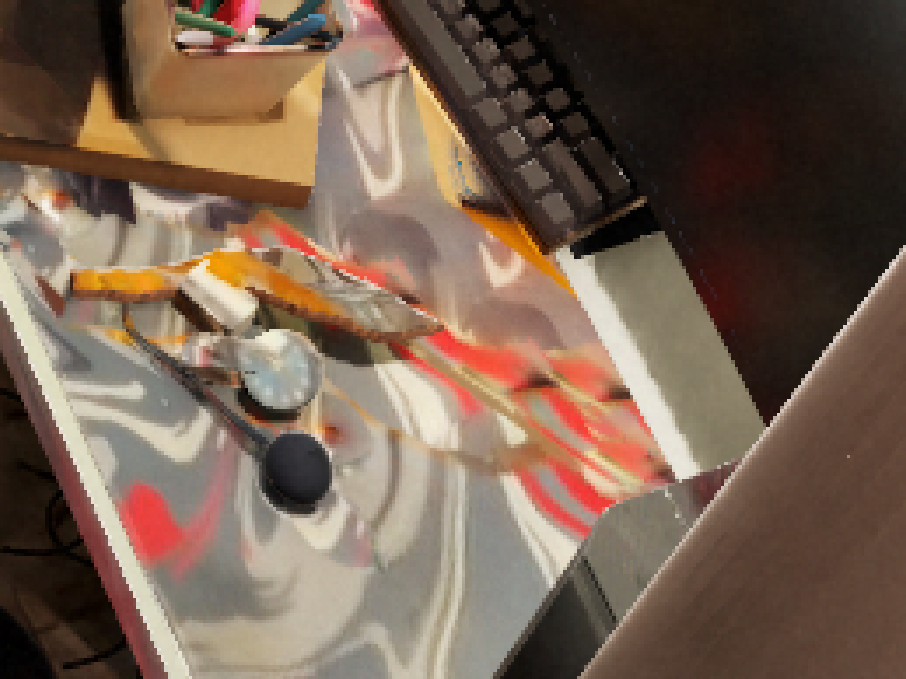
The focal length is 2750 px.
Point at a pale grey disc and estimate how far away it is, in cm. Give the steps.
Position in the image: (281, 372)
Edge pixels: (182, 371), (321, 371)
Span in the image = 321 - 182 = 139 px
Actual span ≈ 7.5 cm
Distance from the camera = focal length × actual span / span in the image = 2750 × 7.5 / 139 = 148.4 cm
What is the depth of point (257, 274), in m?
1.490
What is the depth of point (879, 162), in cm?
125.0
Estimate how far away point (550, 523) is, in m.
1.476
